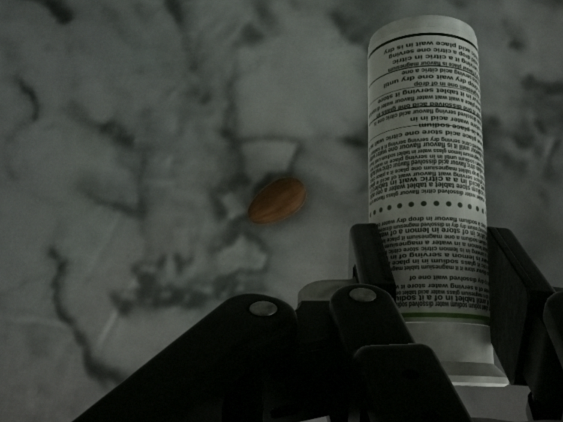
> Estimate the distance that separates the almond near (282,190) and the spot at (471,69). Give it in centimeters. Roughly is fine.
approx. 7 centimetres
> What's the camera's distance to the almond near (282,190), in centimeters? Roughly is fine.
approx. 22 centimetres
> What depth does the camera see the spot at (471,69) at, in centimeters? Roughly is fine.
approx. 17 centimetres
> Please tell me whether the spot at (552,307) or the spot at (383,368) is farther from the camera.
the spot at (552,307)
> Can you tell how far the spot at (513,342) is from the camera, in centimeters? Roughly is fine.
approx. 14 centimetres
